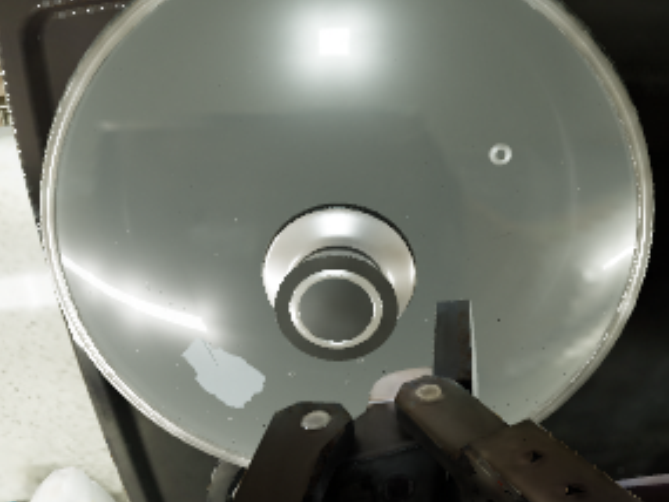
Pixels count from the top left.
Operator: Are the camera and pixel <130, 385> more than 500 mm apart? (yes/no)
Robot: no
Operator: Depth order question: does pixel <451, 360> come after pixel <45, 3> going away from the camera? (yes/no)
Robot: no
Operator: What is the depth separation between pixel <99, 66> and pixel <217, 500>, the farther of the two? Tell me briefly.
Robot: 215 mm more distance.
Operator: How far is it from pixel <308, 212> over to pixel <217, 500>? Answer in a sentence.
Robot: I'd say 290 mm.
